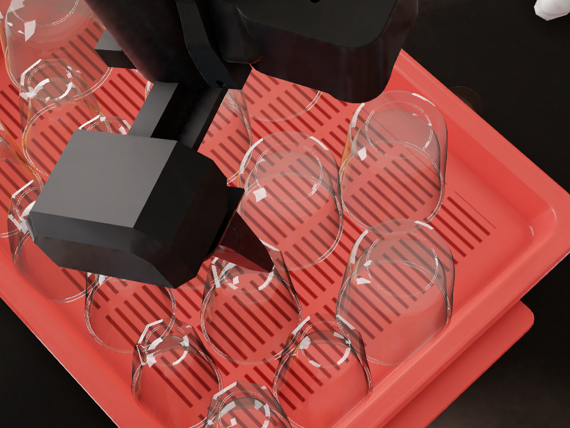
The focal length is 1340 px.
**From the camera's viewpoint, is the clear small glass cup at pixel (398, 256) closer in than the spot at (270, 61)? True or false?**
false

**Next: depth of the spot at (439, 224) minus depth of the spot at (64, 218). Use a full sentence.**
The spot at (439, 224) is more remote from the camera than the spot at (64, 218) by 24.3 centimetres.

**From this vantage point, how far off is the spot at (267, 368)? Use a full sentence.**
Looking through the camera, the spot at (267, 368) is about 64.0 centimetres away.

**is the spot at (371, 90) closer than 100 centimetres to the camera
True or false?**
true

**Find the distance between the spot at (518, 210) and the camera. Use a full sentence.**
Seen from the camera, the spot at (518, 210) lies at a depth of 67.4 centimetres.

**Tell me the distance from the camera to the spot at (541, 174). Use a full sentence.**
From the lens, the spot at (541, 174) is about 66.4 centimetres away.

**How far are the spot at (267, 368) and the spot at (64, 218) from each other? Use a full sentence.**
The direct distance between the spot at (267, 368) and the spot at (64, 218) works out to 23.1 centimetres.

